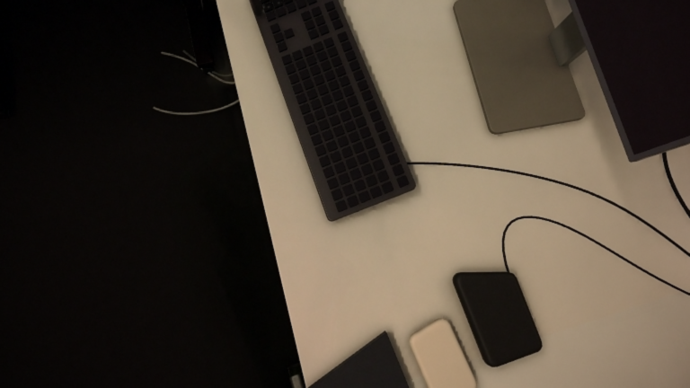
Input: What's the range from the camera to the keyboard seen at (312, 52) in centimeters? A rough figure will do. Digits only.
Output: 58
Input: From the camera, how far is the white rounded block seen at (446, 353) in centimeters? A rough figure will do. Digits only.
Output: 48
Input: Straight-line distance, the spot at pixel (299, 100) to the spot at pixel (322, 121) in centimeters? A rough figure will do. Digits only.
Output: 5
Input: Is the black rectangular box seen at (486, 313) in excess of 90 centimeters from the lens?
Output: no
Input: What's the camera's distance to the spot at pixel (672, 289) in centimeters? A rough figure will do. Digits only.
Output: 53
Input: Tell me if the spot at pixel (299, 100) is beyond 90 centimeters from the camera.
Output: no
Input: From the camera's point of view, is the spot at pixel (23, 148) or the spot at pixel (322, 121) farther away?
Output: spot at pixel (23, 148)
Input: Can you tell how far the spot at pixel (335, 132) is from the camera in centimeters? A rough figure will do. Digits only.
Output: 55
